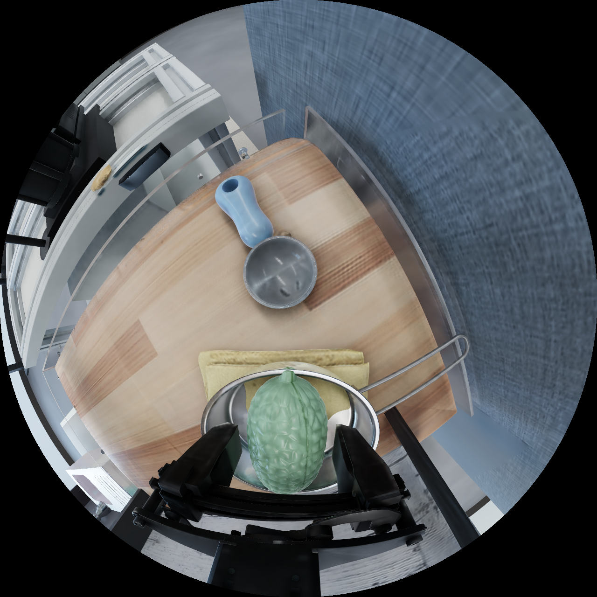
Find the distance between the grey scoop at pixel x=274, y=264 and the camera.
0.114 m
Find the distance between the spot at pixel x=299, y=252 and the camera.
0.108 m
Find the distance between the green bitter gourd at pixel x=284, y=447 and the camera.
0.073 m
